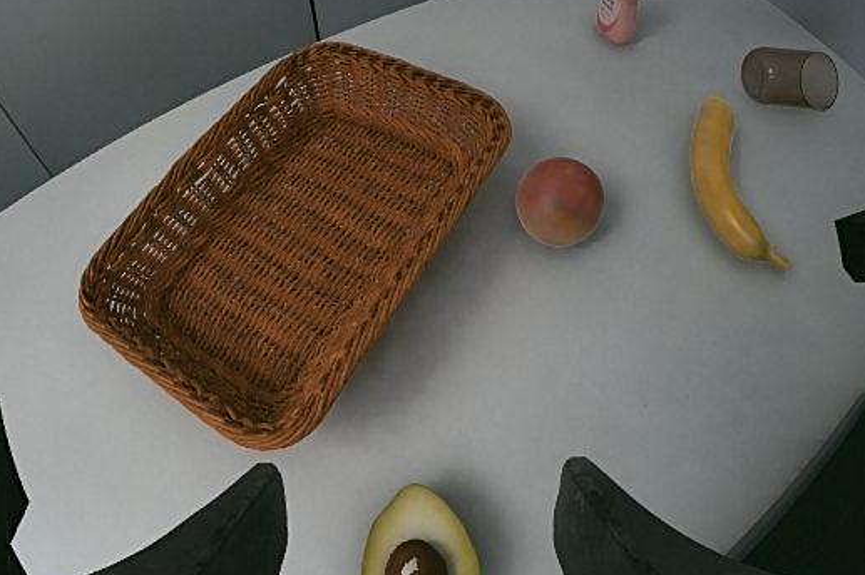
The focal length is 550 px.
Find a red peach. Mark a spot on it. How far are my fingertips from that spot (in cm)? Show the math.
Where the fingertips would meet: pixel (420, 496), depth: about 12.2 cm
Red peach: pixel (549, 194), depth: about 35.7 cm
Forward = object depth - fingertip depth = 35.7 - 12.2 = 23.5 cm
Right of the fingertips: about 9.8 cm
Down from the fingertips: about -11.6 cm
Distance = sqrt(forward^2 + right^2 + down^2) = sqrt(23.5^2 + 9.8^2 + (-11.6)^2) = 28.0 cm
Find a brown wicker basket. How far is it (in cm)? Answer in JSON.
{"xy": [270, 400], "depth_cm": 32.3}
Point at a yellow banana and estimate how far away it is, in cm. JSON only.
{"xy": [710, 188], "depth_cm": 38.1}
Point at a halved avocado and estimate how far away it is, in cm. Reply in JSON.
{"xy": [417, 544], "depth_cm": 27.0}
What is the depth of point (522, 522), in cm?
31.0
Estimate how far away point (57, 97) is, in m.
0.512
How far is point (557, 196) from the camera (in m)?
0.355
